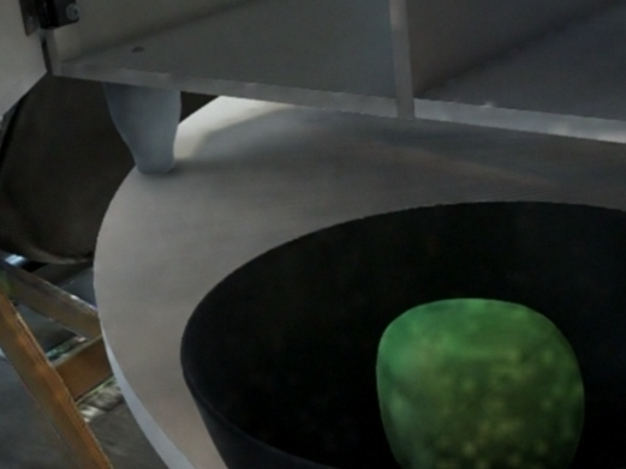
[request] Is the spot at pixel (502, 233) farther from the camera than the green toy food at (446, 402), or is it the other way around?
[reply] The spot at pixel (502, 233)
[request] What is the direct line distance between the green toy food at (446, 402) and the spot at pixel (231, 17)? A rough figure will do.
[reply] About 45 cm
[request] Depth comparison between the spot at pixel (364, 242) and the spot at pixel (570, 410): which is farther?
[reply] The spot at pixel (364, 242)
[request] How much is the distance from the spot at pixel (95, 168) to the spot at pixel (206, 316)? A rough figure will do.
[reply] About 132 cm
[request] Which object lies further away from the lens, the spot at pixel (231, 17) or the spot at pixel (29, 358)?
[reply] The spot at pixel (29, 358)
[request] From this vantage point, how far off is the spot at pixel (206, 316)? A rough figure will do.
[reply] About 34 cm
